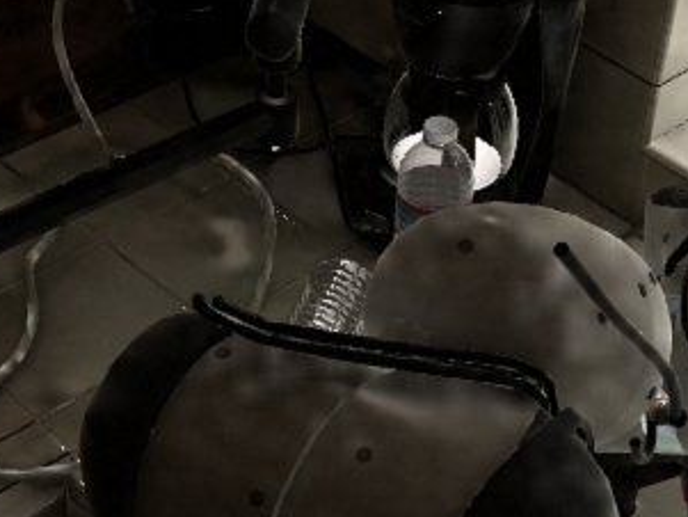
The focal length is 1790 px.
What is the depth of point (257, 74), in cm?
181.7
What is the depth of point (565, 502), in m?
0.64
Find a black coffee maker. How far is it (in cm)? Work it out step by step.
Location: (451, 12)
Edges: (402, 54), (576, 54)
Apparent size = 576 - 402 = 174 px
True size: about 15.6 cm
Depth = focal length * true size / apparent size = 1790 * 15.6 / 174 = 160.5 cm
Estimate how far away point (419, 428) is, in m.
0.65
